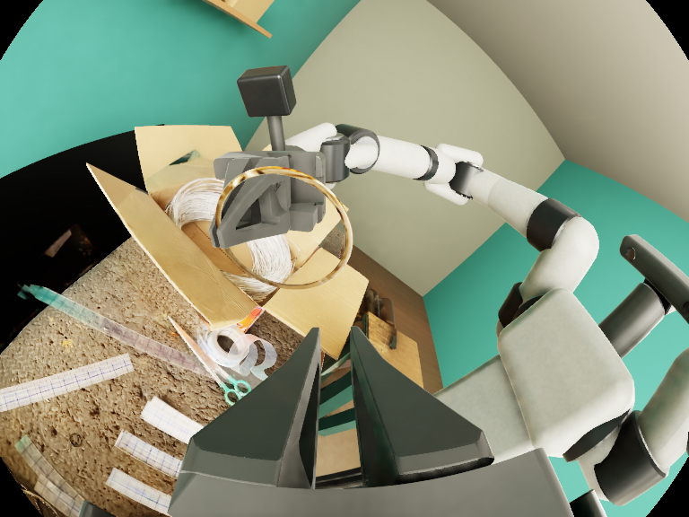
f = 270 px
Q1. Where along the depth axis is the blue lined strip seen at (137,488), counting from the camera (cm)?
A1. By my estimate, the blue lined strip seen at (137,488) is 17.2 centimetres from the camera.

Q2. Give me the range from the camera to point (232,184). In cm, please.
A2. Point (232,184) has a depth from the camera of 14.8 centimetres.

Q3. Checking: how far is point (492,425) from my camera right now (cm)?
A3. Point (492,425) appears at a camera distance of 26.8 centimetres.

Q4. Taking point (555,335) as the closer one, how much farther is the long translucent strip seen at (195,363) (cm)?
A4. The depth offset of the long translucent strip seen at (195,363) relative to point (555,335) is 11.3 centimetres.

Q5. the ring seen at (319,187) further from lens than point (526,229)
A5. nope

Q6. What's the distance to point (203,227) from the camera position (cm)?
A6. By my estimate, point (203,227) is 57.1 centimetres from the camera.

